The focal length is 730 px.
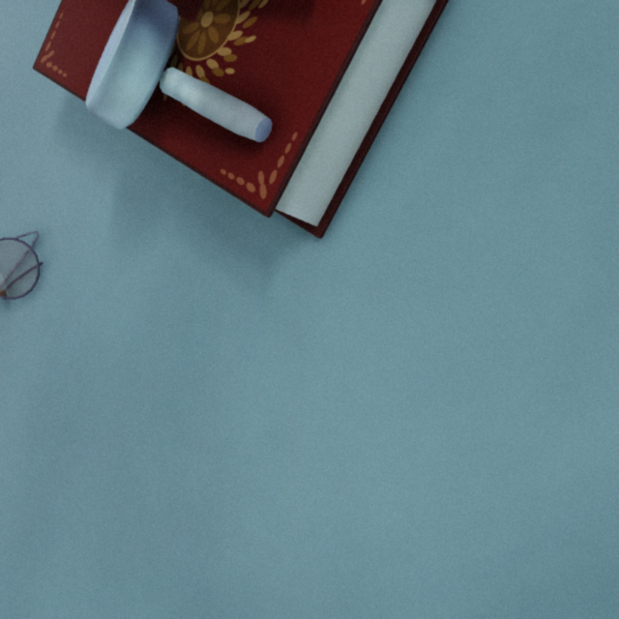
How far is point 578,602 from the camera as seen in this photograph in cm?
31.3

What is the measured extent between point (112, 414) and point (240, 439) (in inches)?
4.66

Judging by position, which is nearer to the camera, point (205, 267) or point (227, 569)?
point (227, 569)

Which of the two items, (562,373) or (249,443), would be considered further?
(249,443)

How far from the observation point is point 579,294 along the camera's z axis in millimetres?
332

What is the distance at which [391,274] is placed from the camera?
392mm

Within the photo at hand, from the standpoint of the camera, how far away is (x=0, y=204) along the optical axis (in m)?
0.631

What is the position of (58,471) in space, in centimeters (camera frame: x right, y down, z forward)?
(-18.3, 11.8, 53.0)

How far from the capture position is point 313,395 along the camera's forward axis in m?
0.409

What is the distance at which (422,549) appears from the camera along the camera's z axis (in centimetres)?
35.8

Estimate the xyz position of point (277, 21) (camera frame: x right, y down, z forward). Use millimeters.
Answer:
(-18, -158, 398)

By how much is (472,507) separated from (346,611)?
91 millimetres

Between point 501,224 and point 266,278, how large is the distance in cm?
14.9

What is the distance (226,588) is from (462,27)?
34.2 cm

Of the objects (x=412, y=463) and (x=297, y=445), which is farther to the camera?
(x=297, y=445)

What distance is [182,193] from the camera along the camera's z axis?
0.498 metres

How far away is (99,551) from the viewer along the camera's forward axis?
1.615 ft
